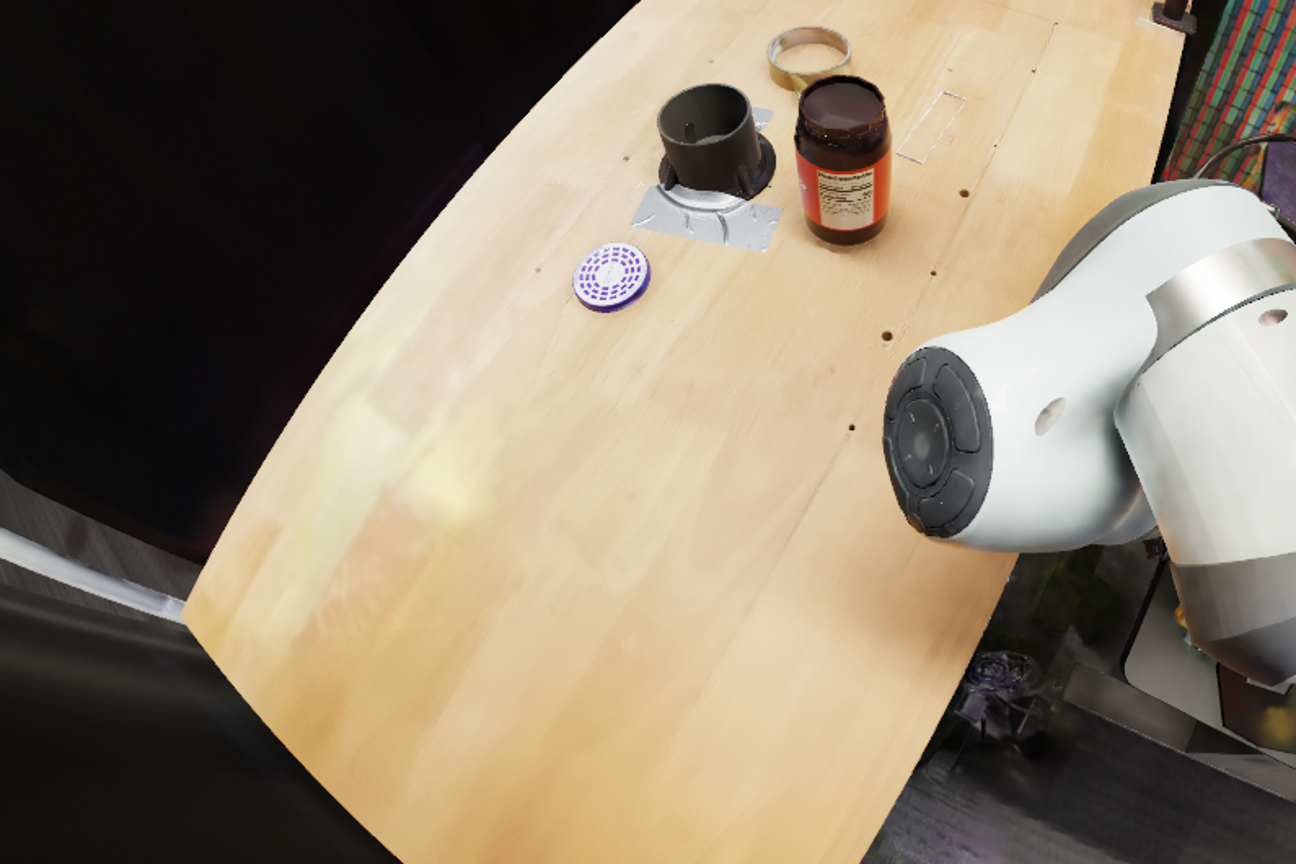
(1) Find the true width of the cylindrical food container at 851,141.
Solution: About 69 mm.
